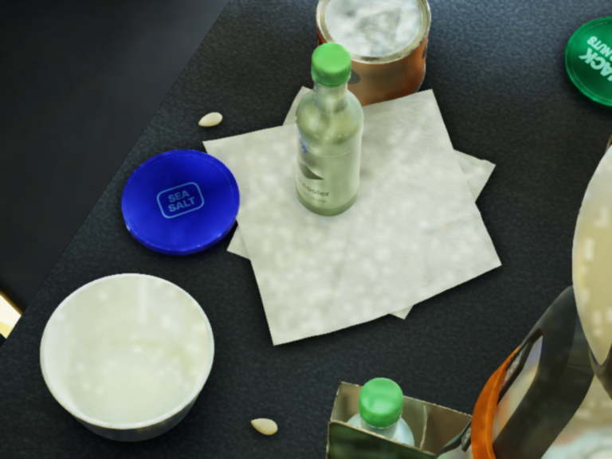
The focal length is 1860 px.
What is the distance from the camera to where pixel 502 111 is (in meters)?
1.405

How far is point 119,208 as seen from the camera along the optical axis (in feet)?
4.456

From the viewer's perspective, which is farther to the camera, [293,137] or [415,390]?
[293,137]

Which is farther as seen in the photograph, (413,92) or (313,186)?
(413,92)

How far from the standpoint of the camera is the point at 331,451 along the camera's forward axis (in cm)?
112.1

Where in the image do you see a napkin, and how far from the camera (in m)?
[403, 213], 1.348 m

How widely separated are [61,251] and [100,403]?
41.2 centimetres

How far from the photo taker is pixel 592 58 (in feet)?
4.669

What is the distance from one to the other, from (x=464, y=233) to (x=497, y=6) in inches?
8.49

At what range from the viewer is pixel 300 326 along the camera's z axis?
129.8 centimetres

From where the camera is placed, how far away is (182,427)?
126.9cm

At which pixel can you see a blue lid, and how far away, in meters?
(162, 215), 1.347 meters

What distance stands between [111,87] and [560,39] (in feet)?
1.610

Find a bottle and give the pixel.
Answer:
[323,184]

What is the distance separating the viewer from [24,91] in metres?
1.746

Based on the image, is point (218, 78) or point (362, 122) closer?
point (362, 122)

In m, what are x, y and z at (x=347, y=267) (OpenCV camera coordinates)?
(0.029, 0.027, 1.325)

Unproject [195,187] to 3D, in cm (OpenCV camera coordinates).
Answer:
(-8.1, -3.1, 135.7)

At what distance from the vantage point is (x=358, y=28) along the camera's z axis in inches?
53.78

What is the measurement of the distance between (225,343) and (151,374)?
2.29 inches

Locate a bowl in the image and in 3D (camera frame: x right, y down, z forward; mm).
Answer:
(143,353), at (-112, 86, 1287)
